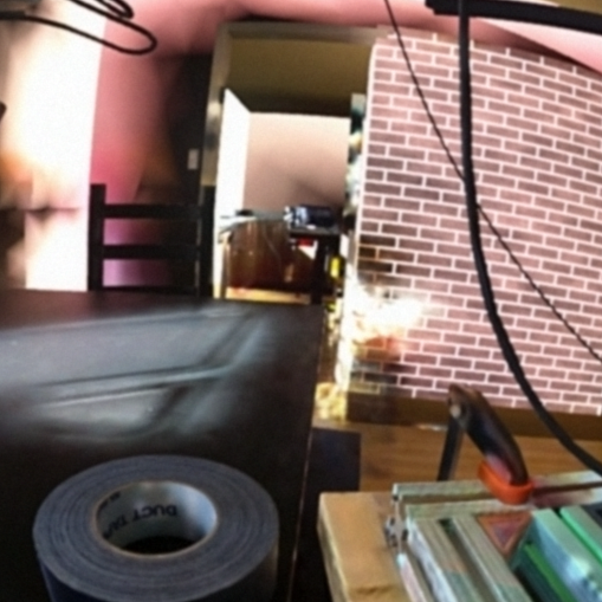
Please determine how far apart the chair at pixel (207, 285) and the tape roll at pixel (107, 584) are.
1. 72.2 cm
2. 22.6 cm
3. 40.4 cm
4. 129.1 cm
4
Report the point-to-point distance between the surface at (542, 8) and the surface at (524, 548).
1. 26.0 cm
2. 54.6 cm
2
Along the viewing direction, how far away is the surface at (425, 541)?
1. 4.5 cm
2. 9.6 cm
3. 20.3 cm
3
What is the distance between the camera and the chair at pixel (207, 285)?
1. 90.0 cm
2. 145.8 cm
2
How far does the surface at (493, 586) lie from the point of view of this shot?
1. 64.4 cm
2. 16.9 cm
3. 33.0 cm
2
